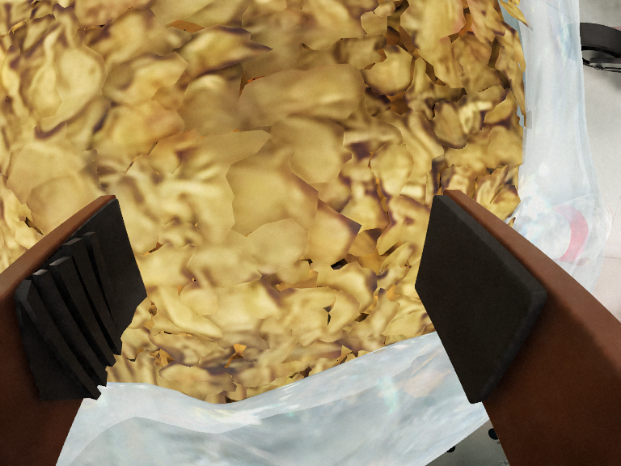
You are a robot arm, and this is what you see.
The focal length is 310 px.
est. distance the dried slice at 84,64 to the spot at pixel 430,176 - 20.8 cm
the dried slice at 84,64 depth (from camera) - 10.5 cm
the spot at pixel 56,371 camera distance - 3.4 cm
